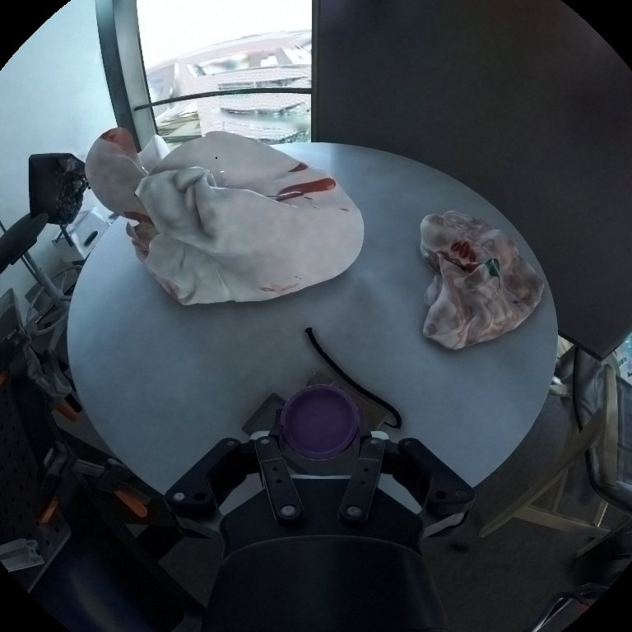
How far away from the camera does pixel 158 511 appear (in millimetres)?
426

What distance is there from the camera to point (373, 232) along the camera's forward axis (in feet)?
1.572

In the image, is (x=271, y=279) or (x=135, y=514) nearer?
(x=271, y=279)

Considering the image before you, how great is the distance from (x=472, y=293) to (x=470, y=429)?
18.0 cm

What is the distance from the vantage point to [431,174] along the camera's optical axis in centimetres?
67.7

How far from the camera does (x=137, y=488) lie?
37.1 centimetres

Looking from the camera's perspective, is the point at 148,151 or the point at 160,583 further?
the point at 148,151

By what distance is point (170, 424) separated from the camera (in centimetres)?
26.6

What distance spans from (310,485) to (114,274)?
50.6cm

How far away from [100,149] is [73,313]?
0.284 metres

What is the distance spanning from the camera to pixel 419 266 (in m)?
0.427

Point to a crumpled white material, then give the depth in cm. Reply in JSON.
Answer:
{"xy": [195, 209], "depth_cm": 18.1}

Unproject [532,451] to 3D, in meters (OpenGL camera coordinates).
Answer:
(0.956, -0.597, -0.846)

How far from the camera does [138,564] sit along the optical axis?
12.7 cm

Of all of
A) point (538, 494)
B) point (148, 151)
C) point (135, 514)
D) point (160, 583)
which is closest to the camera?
point (160, 583)

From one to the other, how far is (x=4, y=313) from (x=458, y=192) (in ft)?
3.568

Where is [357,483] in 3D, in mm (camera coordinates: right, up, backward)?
(18, -74, -105)

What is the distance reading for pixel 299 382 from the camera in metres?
0.305
